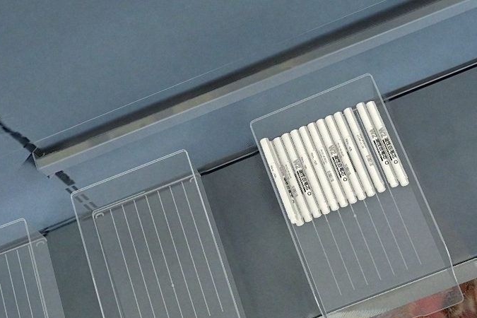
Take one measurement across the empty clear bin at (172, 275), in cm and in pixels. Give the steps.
Real span ≈ 19.4 cm
Edges: (99, 302), (228, 261)
Apparent span = √((228 − 99)² + (302 − 261)²) = 135 px
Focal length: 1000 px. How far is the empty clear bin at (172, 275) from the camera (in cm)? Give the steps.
Depth = focal length × real span / apparent span = 1000 × 19.4 / 135 = 143.7 cm
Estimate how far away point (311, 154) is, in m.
1.476
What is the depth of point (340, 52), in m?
1.265
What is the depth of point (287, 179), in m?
1.480
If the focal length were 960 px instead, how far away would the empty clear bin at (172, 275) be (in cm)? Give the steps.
Depth = focal length × real span / apparent span = 960 × 19.4 / 135 = 138.0 cm
